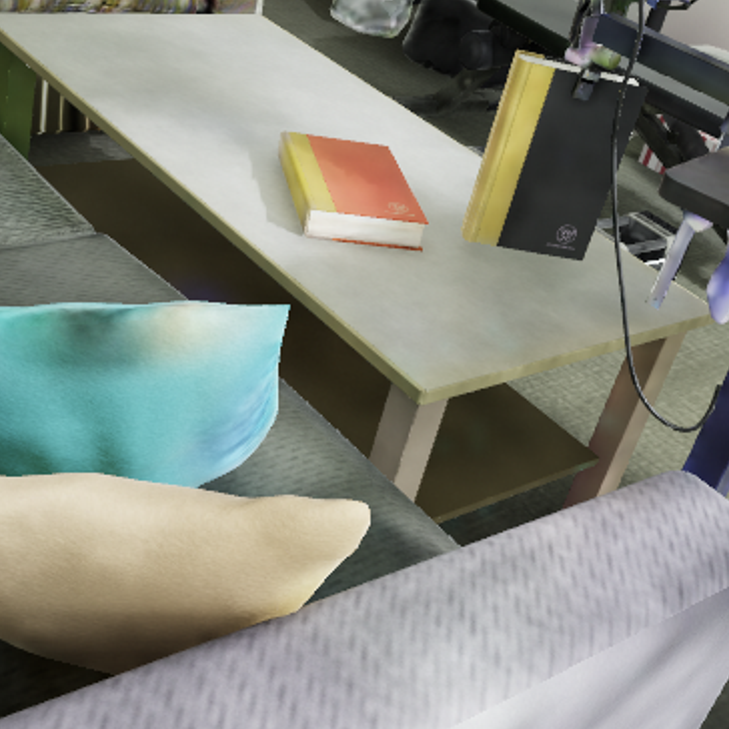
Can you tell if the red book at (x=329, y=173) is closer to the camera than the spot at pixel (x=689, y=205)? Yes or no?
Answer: No
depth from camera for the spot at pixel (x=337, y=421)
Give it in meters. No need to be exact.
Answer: 1.6
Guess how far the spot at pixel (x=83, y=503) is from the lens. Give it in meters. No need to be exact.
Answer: 0.6
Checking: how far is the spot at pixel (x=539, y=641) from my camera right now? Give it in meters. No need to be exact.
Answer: 0.7
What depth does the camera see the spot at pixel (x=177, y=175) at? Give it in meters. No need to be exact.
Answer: 1.5
